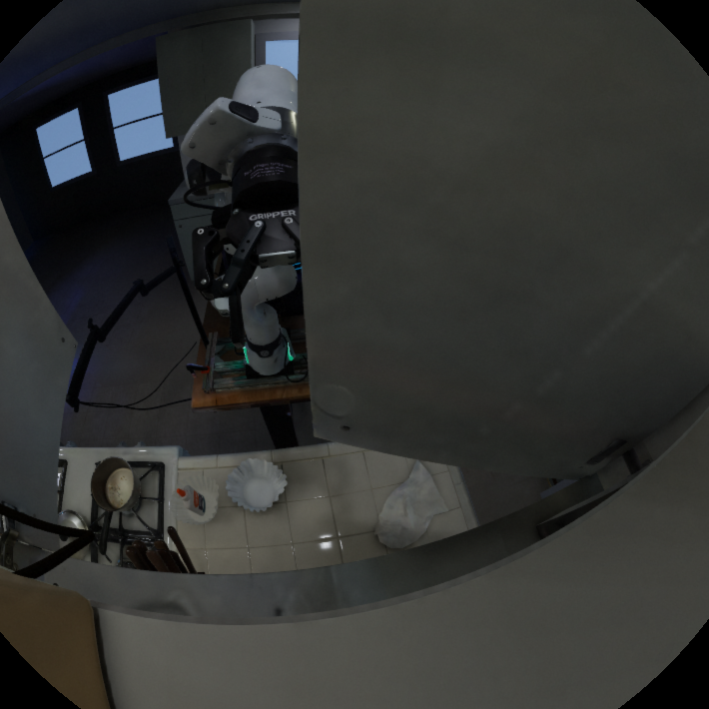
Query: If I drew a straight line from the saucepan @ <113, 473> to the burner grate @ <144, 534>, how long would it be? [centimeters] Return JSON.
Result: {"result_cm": 20}
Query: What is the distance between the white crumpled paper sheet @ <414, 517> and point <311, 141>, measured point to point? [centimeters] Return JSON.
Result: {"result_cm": 79}
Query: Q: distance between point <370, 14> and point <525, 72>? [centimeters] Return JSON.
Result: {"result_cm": 7}
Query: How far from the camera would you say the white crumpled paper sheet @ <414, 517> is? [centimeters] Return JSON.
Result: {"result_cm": 70}
